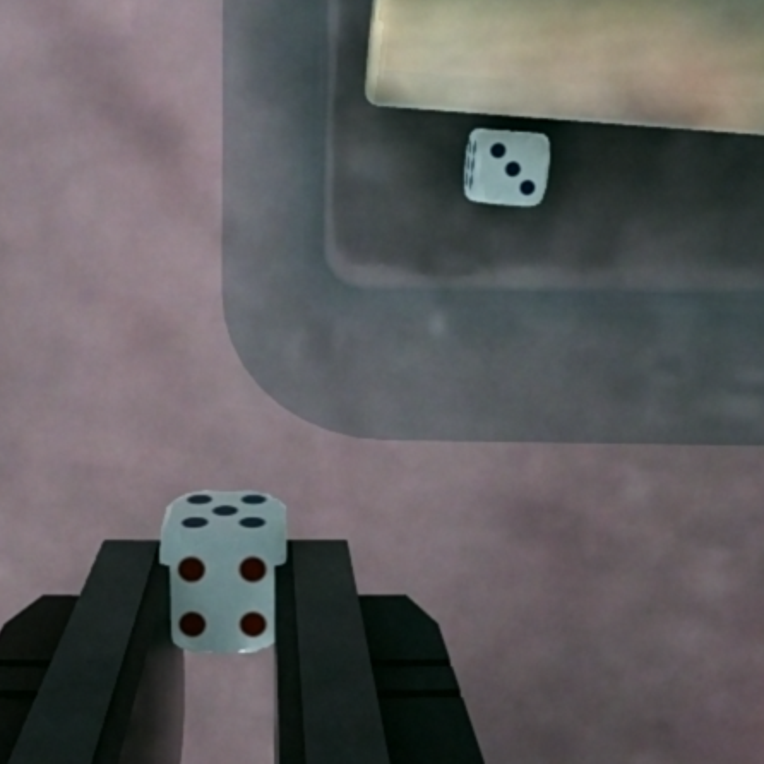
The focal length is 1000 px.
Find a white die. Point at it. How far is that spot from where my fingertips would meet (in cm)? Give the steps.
Where the fingertips would meet: at (223, 677), depth ≈ 8.8 cm
White die: at (220, 600), depth ≈ 8.6 cm
Forward = object depth − fingertip depth = 8.6 − 8.8 = -0.2 cm
Right of the fingertips ≈ 0.0 cm
Down from the fingertips ≈ -0.8 cm
Total distance = √(forward² + right² + down²) = √((-0.2)² + 0.0² + (-0.8)²) = 0.8 cm
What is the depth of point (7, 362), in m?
0.17
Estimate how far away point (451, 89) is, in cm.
13.7
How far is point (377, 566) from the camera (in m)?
0.18
